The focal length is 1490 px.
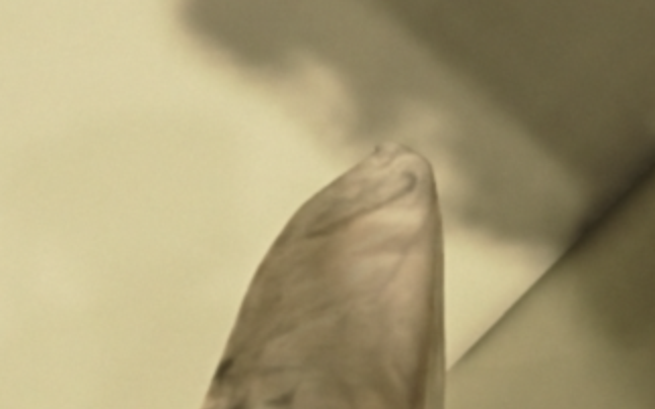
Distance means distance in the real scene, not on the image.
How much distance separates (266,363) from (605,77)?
0.411 m

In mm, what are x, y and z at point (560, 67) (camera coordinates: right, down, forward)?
(78, -46, 495)

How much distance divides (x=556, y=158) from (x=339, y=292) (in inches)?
16.18

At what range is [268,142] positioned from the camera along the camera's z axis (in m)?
0.509

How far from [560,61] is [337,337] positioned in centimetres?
40.4

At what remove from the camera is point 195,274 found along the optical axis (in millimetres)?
531

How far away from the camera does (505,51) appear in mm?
493

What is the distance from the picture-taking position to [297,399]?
9.5 centimetres

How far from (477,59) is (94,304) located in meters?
0.162

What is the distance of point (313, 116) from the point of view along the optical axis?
19.87 inches

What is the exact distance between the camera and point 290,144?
0.509 m

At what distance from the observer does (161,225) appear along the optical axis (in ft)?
1.716

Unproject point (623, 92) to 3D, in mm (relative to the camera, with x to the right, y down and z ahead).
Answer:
(100, -38, 497)

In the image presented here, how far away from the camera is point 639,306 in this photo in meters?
0.451

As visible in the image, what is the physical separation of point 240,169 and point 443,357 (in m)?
0.399

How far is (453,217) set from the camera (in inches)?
20.41

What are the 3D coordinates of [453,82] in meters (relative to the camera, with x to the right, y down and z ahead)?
(0.042, -0.041, 0.498)

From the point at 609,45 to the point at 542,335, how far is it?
0.327 feet
